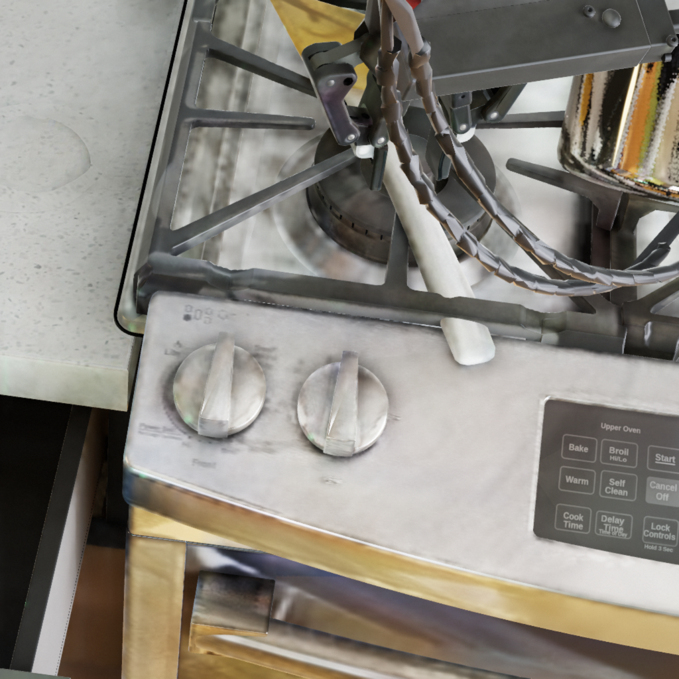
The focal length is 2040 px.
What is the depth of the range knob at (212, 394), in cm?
113.8
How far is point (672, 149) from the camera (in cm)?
113.9
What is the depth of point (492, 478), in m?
1.133
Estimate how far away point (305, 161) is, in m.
1.317
